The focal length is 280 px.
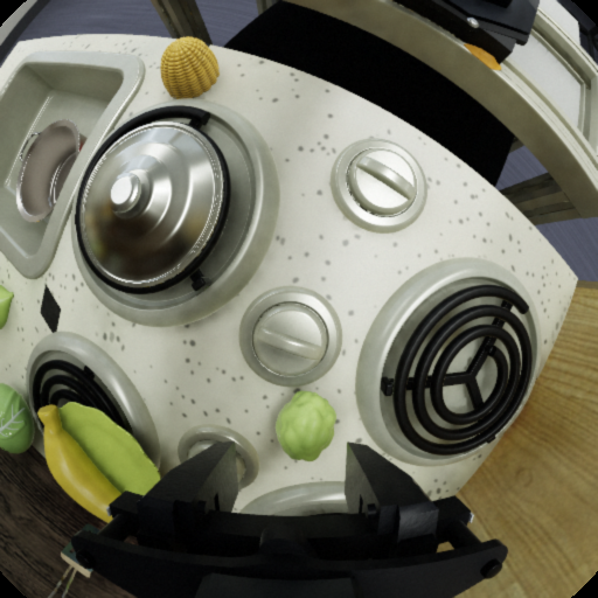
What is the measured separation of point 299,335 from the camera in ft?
0.445

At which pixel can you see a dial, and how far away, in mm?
[384, 187], 128 mm

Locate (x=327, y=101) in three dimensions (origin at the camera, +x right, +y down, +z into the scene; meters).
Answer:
(0.017, -0.116, 0.134)

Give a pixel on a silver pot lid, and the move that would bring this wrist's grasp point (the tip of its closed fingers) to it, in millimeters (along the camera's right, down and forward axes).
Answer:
[139,210], offset (-69, -109, 10)

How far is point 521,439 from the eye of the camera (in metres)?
0.136

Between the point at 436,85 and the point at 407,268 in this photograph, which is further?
the point at 436,85

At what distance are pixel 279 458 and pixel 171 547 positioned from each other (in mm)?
123

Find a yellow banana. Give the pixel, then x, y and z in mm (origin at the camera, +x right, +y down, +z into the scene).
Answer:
(62, 466), at (-149, 106, 107)

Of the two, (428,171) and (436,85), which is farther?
(436,85)

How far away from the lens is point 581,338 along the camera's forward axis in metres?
0.124

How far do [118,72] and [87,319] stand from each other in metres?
0.185

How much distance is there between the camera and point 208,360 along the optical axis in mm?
149

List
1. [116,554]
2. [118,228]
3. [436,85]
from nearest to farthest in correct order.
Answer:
1. [116,554]
2. [118,228]
3. [436,85]

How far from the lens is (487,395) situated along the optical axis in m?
0.147

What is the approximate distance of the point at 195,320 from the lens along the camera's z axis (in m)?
0.143

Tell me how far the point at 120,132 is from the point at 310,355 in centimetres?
16.3

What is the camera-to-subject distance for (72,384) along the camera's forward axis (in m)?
0.136

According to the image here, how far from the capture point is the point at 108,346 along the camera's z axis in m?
0.149

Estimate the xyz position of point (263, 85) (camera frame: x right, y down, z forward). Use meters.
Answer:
(-0.022, -0.129, 0.133)

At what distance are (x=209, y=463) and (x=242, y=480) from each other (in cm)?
10.1
